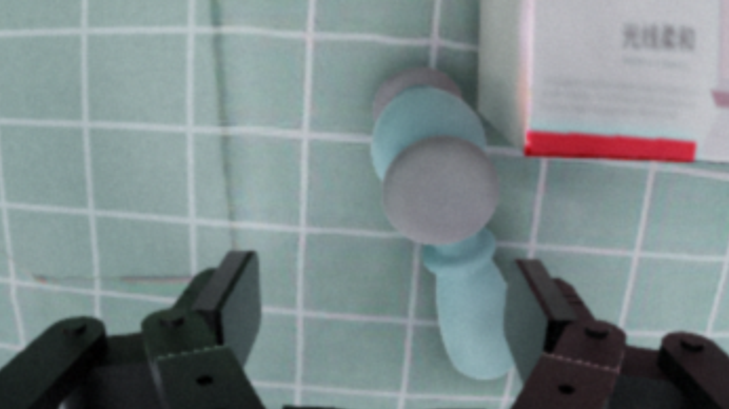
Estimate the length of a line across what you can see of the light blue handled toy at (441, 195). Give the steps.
Physical span ≈ 12.3 cm
Endpoints: (403, 69), (497, 377)
Span in the image = √((497 − 403)² + (377 − 69)²) = 322 px
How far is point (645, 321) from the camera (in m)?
0.26
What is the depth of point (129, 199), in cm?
24.7
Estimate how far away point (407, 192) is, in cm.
16.8
